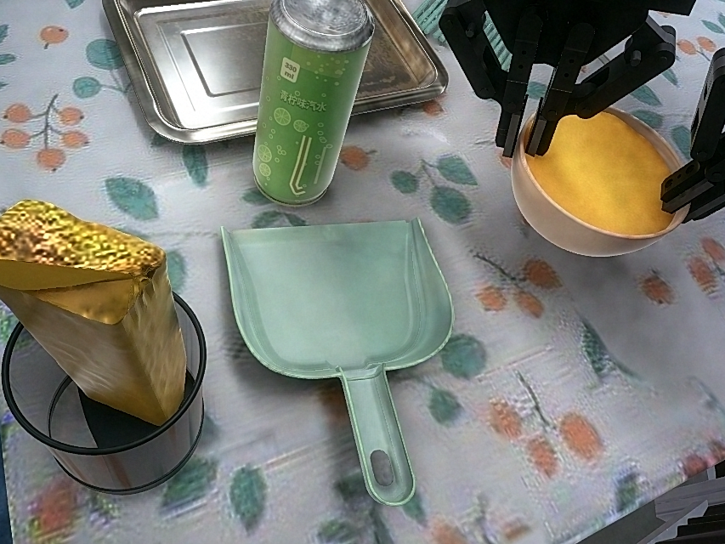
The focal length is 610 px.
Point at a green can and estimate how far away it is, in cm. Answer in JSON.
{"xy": [323, 96], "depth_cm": 34.7}
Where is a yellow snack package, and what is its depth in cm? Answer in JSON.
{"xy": [82, 280], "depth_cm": 19.5}
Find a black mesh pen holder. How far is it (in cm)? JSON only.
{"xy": [136, 461], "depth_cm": 27.1}
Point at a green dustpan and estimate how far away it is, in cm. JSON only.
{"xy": [363, 331], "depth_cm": 39.2}
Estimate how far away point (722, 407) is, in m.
0.417
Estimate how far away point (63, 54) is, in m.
0.469
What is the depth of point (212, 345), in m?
0.372
